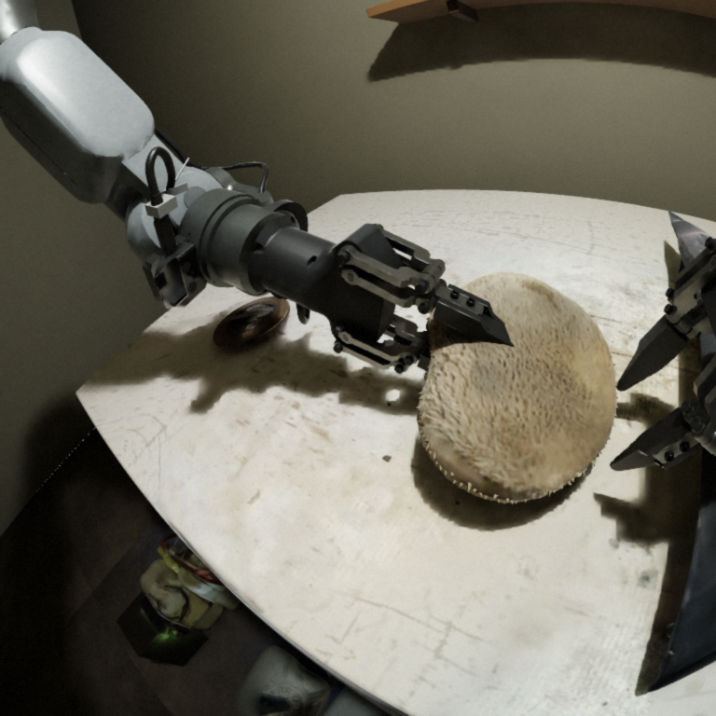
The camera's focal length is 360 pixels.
closer one (pixel x=353, y=309, pixel x=188, y=122): Pixel x=353, y=309
camera proximity pixel x=165, y=681 vs pixel x=471, y=10: Pixel x=471, y=10
pixel x=515, y=283 camera depth: 8 in
